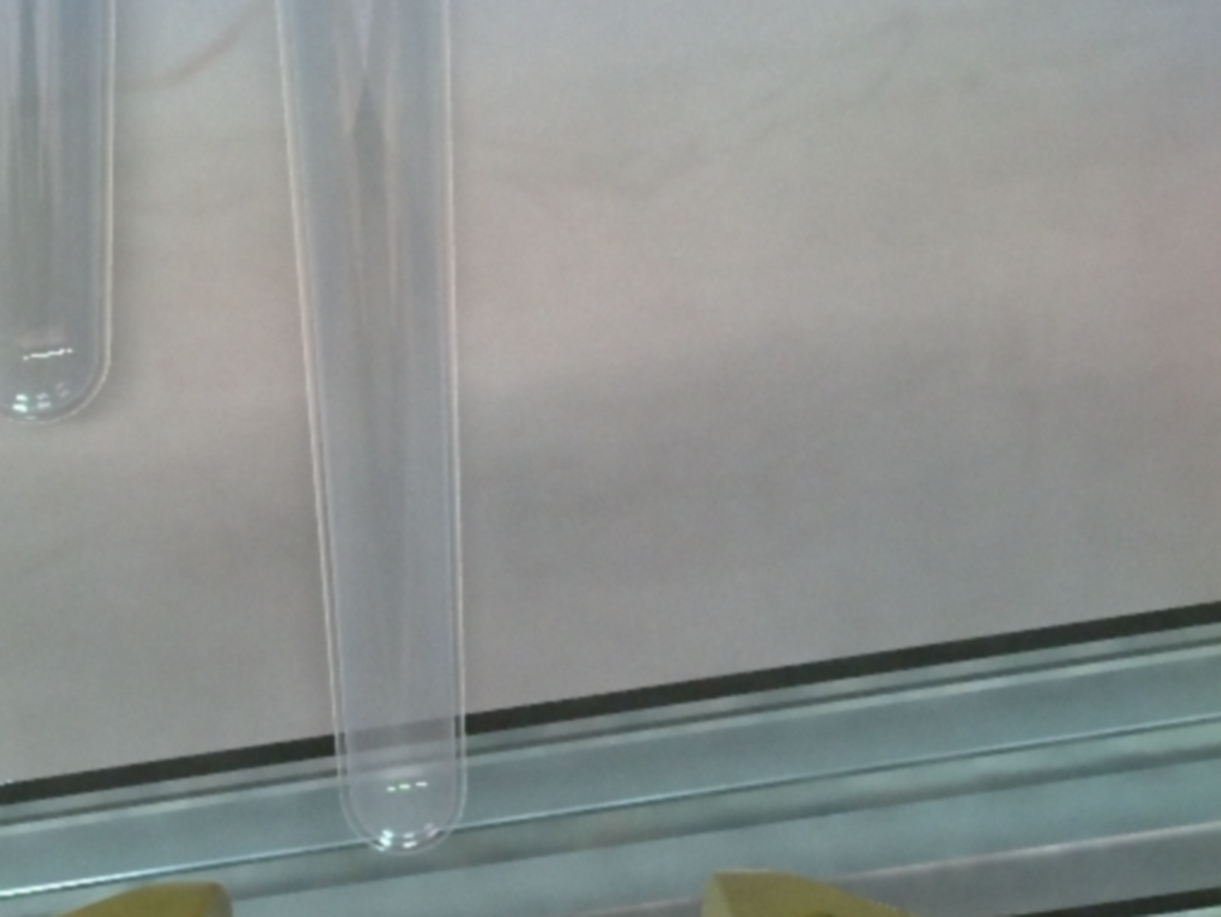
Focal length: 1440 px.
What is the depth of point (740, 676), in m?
0.177
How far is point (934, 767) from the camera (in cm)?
18.7
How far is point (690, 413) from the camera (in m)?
0.138
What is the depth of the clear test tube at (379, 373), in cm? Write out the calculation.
Real span ≈ 1.3 cm
Endpoints: (306, 379), (456, 368)
Span in pixels = sqrt((456 - 306)^2 + (379 - 368)^2) = 150 px
Depth = focal length * real span / span in pixels = 1440 * 1.3 / 150 = 12.5 cm
